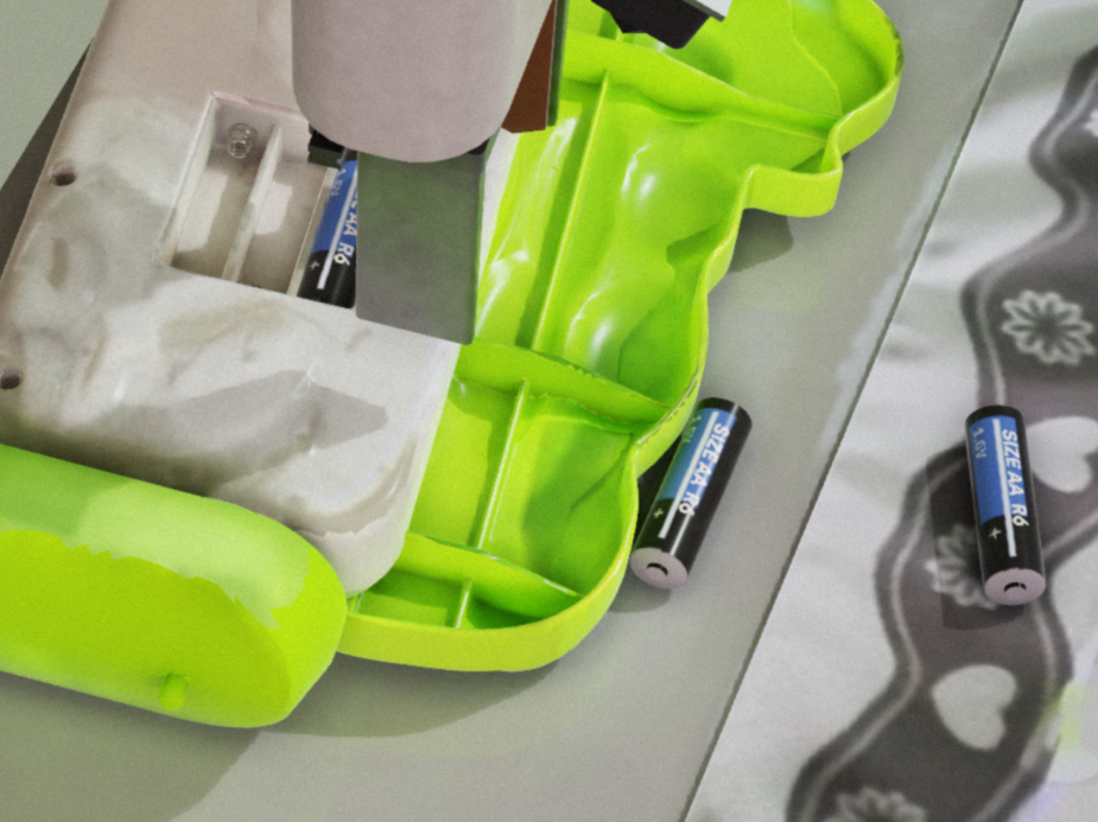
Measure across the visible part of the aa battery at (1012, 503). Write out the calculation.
Real size ≈ 1.4 cm
Endpoints: (974, 508), (1034, 501)
Size in pixels = √((1034 − 974)² + (508 − 501)²) = 60 px
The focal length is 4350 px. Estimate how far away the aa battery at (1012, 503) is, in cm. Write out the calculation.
Depth = focal length × real size ÷ size in pixels = 4350 × 1.4 ÷ 60 = 101.5 cm
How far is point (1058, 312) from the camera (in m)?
1.06
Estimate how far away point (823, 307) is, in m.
1.06
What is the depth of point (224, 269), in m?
1.01
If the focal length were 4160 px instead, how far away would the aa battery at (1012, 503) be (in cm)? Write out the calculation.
Depth = focal length × real size ÷ size in pixels = 4160 × 1.4 ÷ 60 = 97.1 cm
